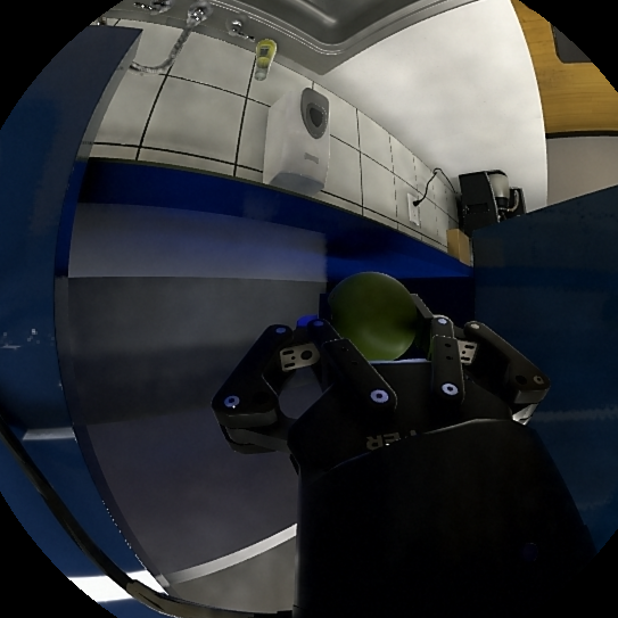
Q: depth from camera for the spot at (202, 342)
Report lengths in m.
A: 0.41
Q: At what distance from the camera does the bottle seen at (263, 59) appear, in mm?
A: 391
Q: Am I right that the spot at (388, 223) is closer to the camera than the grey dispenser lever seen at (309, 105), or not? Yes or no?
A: no
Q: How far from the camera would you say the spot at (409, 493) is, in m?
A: 0.03
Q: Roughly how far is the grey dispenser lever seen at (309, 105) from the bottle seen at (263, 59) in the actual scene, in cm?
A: 19
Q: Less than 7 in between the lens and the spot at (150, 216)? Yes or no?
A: yes
